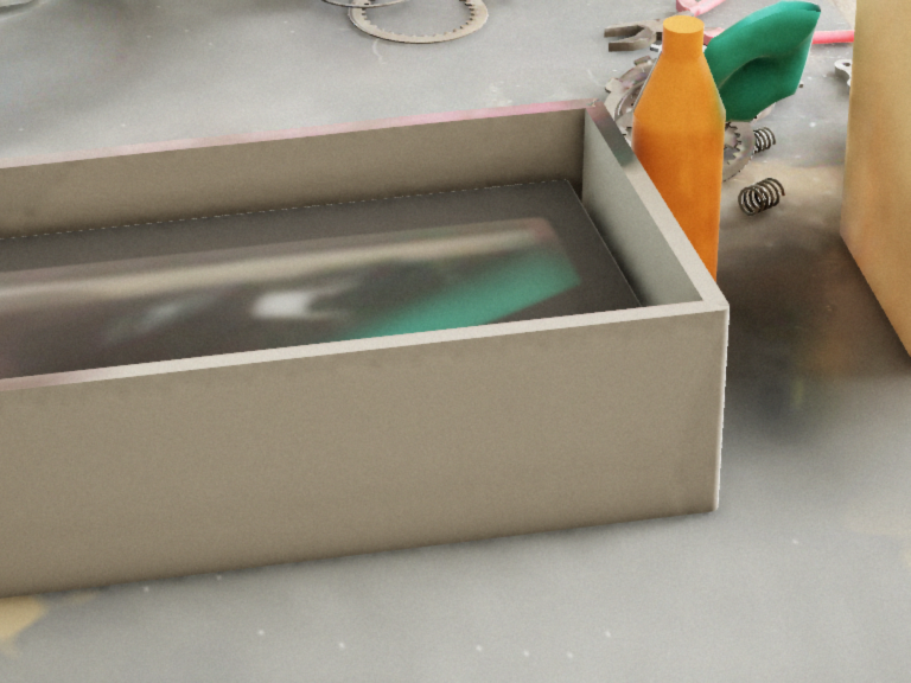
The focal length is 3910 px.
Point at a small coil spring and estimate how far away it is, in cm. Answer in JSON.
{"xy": [762, 193], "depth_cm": 286.5}
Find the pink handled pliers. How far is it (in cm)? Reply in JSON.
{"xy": [649, 31], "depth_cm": 309.8}
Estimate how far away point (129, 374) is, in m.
2.365
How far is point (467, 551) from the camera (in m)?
2.466
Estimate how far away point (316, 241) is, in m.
2.607
